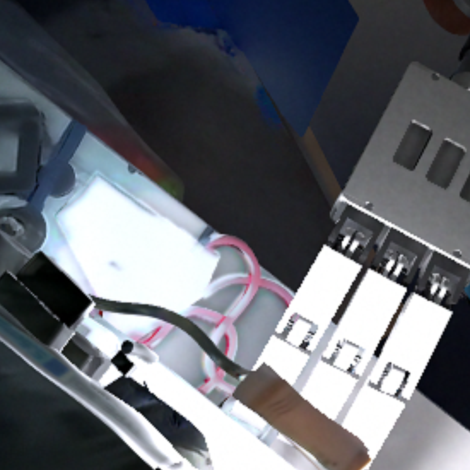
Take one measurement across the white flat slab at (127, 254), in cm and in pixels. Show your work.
Physical span ≈ 13.1 cm
Edges: (61, 209), (196, 301)
Apparent span = √((196 − 61)² + (301 − 209)²) = 163 px
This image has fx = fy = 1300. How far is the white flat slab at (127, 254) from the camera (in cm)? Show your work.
Depth = focal length × physical span / apparent span = 1300 × 13.1 / 163 = 104.5 cm
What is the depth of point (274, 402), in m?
0.71
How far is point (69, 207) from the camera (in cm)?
101.6
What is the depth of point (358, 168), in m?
0.81
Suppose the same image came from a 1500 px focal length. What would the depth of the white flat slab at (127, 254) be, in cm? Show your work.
Depth = focal length × physical span / apparent span = 1500 × 13.1 / 163 = 120.6 cm
